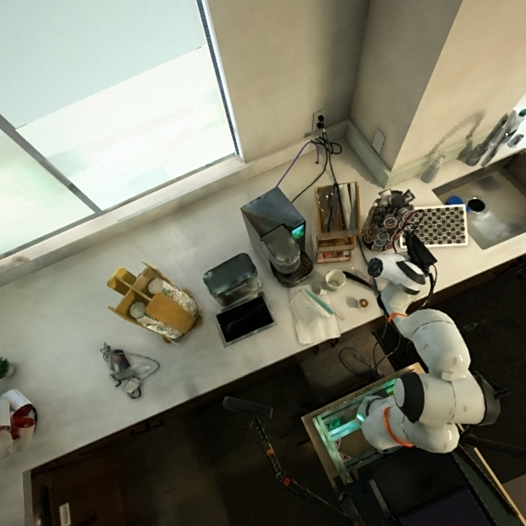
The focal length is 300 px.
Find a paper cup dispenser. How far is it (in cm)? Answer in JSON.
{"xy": [135, 294], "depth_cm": 117.6}
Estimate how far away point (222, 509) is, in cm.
195.9
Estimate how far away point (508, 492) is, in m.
1.753
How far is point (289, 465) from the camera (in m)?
1.984
